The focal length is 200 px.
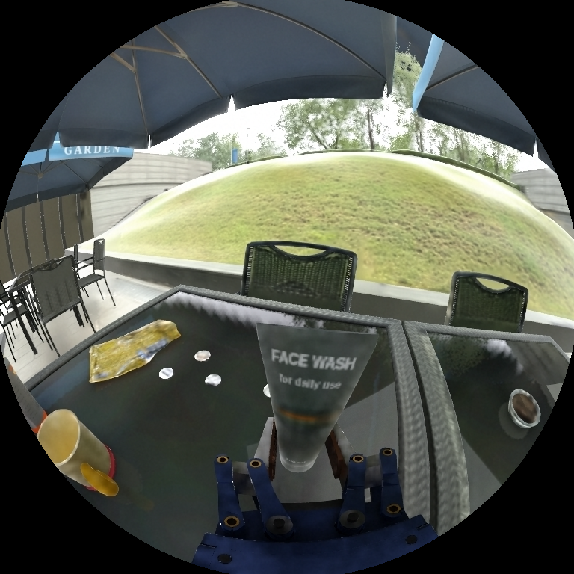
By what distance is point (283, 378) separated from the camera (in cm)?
8.9

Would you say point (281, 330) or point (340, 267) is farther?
point (340, 267)

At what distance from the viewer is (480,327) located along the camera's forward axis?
0.550 metres

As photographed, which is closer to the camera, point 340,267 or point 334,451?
point 334,451

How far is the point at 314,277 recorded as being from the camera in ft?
2.638

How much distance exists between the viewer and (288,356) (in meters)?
0.086

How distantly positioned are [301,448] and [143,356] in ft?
1.286

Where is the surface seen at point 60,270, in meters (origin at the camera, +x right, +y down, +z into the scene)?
(-1.819, -0.129, 0.874)

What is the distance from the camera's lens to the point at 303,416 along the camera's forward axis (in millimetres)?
92

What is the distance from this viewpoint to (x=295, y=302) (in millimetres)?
836

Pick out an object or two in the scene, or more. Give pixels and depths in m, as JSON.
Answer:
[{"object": "chair", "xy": [470, 302], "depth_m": 0.561}, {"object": "yellow snack packet", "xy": [142, 345], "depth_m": 0.368}, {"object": "grey tube", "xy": [340, 359], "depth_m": 0.081}]

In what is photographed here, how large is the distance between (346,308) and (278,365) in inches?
27.08

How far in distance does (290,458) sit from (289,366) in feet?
0.319

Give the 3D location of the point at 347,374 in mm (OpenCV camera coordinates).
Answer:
(27, 40, 83)

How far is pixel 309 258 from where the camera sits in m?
0.810

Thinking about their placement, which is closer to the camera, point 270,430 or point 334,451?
point 334,451

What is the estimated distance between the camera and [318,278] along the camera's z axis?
0.797 metres

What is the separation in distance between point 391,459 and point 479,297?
865 millimetres
